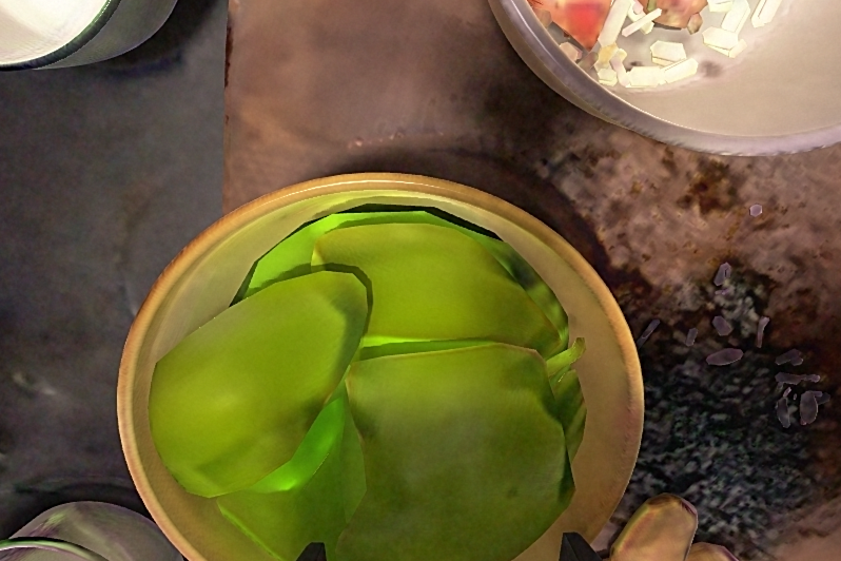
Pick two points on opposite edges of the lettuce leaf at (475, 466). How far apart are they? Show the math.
Physical size: about 4.8 cm
Opposite edges: (365, 479), (568, 456)
Apparent size = sqrt((568 - 365)^2 + (479 - 456)^2) = 204 px
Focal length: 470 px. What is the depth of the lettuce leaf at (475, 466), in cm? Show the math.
Distance from the camera = focal length * physical size / apparent size = 470 * 4.8 / 204 = 11.1 cm
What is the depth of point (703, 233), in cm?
15.0
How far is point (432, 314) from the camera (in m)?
0.106
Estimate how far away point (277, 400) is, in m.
0.106
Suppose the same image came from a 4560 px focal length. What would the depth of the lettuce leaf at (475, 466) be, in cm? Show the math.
Distance from the camera = focal length * physical size / apparent size = 4560 * 4.8 / 204 = 107.3 cm
